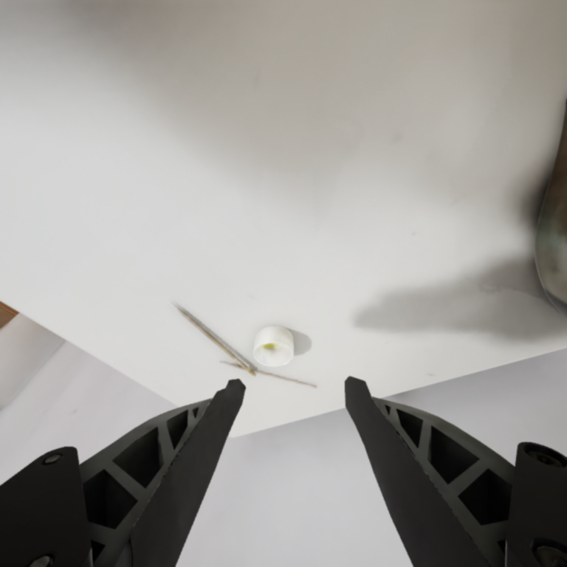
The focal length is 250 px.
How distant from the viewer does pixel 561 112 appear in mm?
113

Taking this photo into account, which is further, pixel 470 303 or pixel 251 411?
pixel 251 411

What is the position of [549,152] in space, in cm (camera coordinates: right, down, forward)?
(13.0, -6.4, 12.3)

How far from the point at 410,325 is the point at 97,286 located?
233 mm

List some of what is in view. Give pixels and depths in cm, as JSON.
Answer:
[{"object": "white bottle cap", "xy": [278, 347], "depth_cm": 21.2}, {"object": "wooden stick", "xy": [236, 359], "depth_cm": 21.7}]

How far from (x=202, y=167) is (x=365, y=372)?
0.215 meters

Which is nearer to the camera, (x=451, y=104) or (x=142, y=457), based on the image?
(x=142, y=457)

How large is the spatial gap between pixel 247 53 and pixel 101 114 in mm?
71

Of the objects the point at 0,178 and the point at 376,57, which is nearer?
the point at 376,57

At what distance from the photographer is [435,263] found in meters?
0.163

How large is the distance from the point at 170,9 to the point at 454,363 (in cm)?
29.6

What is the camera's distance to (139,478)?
68 mm

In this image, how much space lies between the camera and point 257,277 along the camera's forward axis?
0.170 metres

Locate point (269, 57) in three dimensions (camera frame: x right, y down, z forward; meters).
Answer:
(-0.006, -0.092, 0.103)

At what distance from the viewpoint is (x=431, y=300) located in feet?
0.596

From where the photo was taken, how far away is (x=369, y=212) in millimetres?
142

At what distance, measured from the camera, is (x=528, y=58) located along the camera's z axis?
0.102 m

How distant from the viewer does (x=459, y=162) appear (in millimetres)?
126
